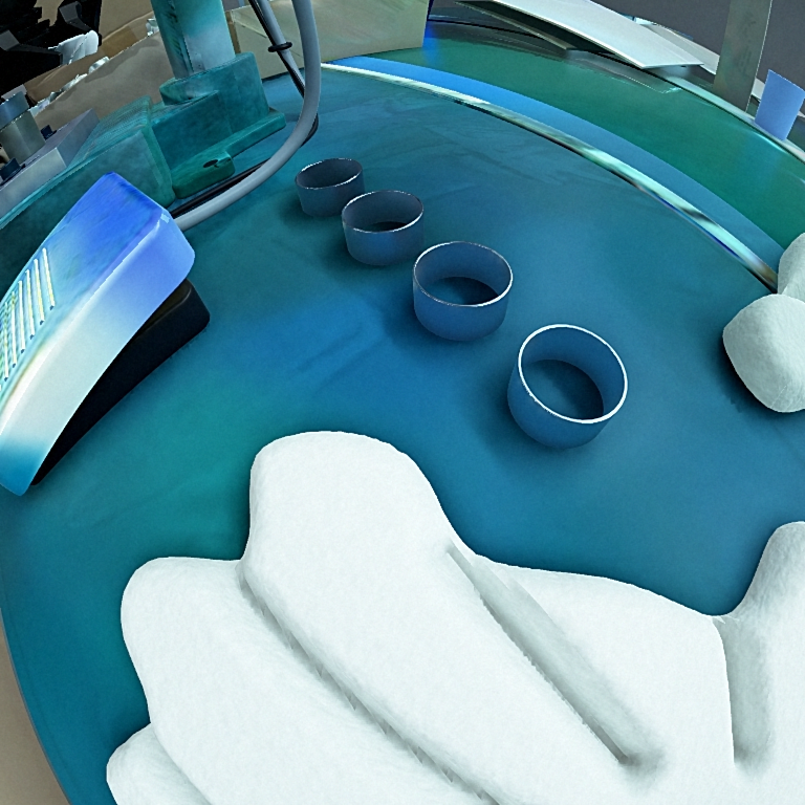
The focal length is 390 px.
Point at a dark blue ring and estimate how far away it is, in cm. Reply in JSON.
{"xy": [466, 323], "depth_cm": 7.9}
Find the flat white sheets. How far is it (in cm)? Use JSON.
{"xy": [565, 26], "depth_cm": 22.6}
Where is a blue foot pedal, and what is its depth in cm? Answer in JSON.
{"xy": [113, 245], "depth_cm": 6.4}
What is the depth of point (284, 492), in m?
0.057
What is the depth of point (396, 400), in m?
0.078
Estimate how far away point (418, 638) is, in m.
0.045
